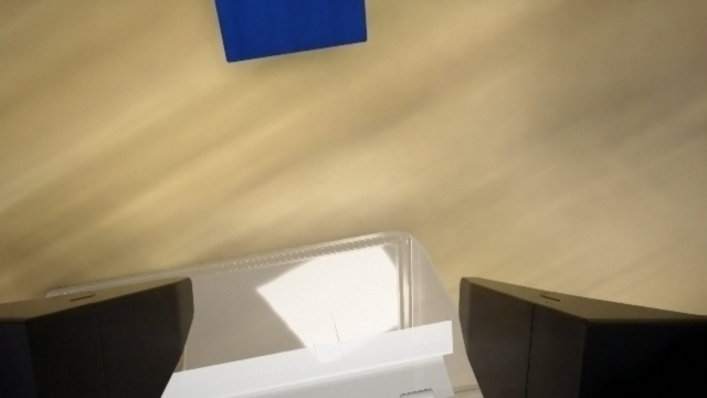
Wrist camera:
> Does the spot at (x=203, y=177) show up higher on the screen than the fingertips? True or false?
true
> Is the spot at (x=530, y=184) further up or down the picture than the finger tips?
up
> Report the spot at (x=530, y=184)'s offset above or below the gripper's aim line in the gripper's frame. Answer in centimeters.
down: 4.0 cm
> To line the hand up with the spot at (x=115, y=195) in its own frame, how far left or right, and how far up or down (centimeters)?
left: 10.6 cm and down: 3.1 cm
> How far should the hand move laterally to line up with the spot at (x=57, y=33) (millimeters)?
left: 112 mm
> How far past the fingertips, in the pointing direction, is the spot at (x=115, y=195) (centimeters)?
around 16.6 cm
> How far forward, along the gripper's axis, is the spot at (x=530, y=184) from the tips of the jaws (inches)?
around 8.4 in
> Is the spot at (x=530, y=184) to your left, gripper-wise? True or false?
false
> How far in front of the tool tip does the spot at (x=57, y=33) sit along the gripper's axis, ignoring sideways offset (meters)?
around 0.138 m
